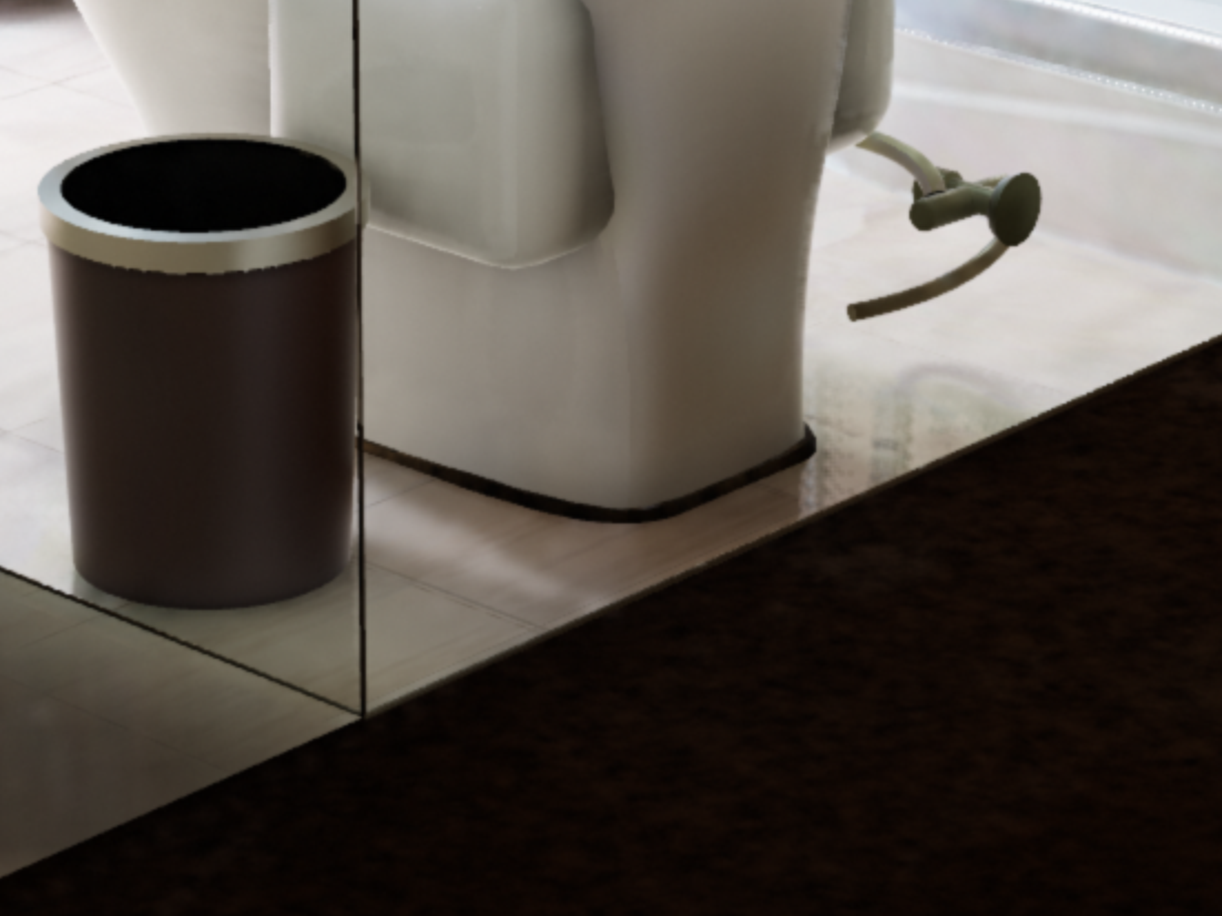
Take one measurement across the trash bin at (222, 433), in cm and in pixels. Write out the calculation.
Physical size ≈ 35.1 cm
Edge pixels: (195, 133), (202, 609)
Apparent size = √((202 - 195)² + (609 - 133)²) = 476 px
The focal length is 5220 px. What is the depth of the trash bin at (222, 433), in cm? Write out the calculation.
Distance = focal length × physical size / apparent size = 5220 × 35.1 / 476 = 384.9 cm
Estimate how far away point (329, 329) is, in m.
3.605
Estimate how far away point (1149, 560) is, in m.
3.697
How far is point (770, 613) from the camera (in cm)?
362.8
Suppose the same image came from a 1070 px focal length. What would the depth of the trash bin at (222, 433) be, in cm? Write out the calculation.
Distance = focal length × physical size / apparent size = 1070 × 35.1 / 476 = 78.9 cm
